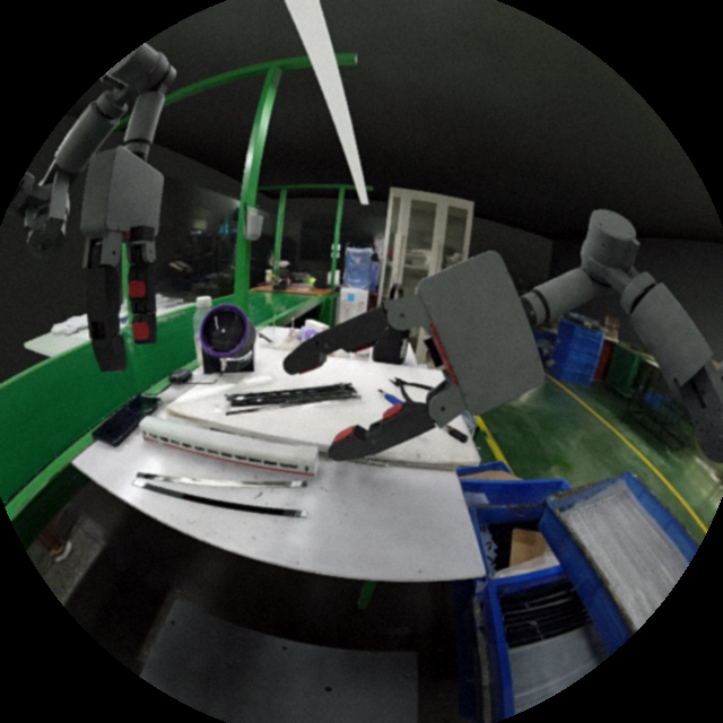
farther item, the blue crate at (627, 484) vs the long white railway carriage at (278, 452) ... The blue crate.
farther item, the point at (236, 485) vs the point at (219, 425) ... The point at (219, 425).
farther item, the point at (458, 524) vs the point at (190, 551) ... The point at (190, 551).
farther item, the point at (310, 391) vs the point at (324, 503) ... The point at (310, 391).
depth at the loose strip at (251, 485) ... 300 mm.
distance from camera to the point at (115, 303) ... 232 mm.
